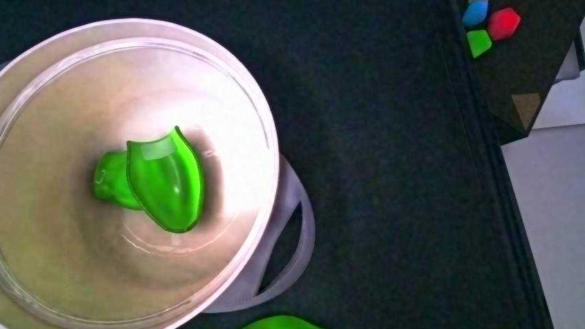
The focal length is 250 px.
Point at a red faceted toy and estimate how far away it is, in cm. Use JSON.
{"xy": [502, 28], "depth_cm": 26.2}
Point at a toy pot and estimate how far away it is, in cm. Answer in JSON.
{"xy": [23, 269], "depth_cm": 9.1}
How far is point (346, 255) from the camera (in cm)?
13.6
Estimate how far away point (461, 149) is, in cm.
14.9
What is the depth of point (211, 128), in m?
0.148
